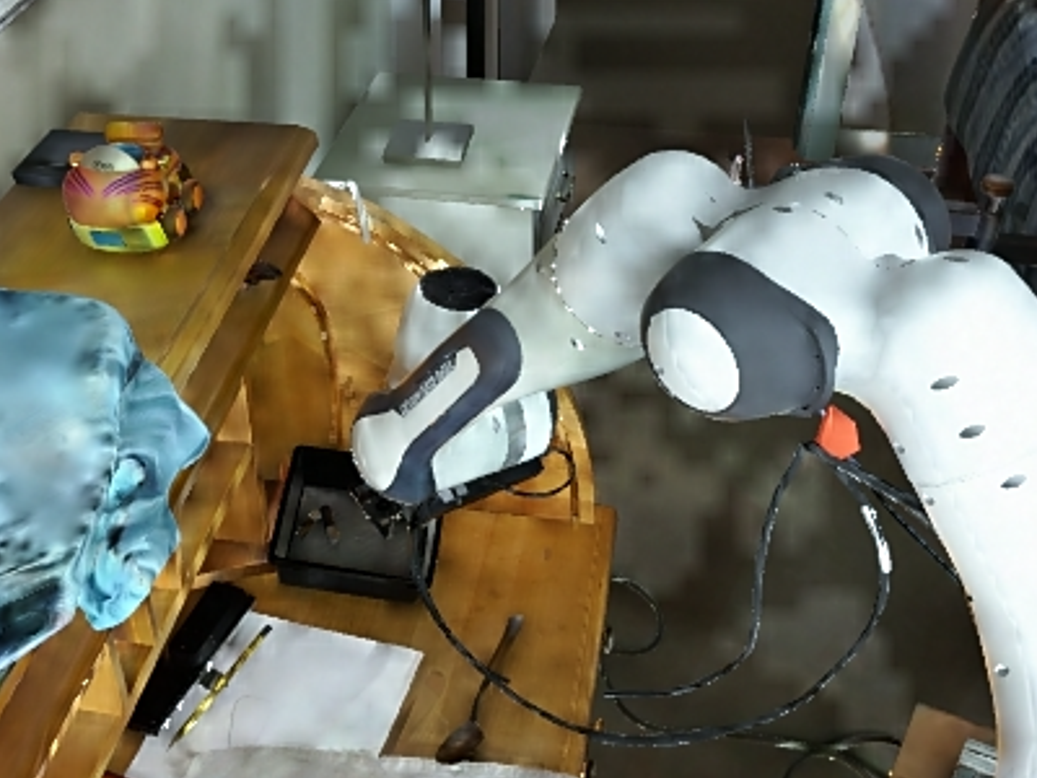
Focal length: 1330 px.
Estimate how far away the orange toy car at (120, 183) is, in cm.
111.8
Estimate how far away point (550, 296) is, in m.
0.918
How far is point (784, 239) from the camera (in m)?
0.757
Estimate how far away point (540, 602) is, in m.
1.389
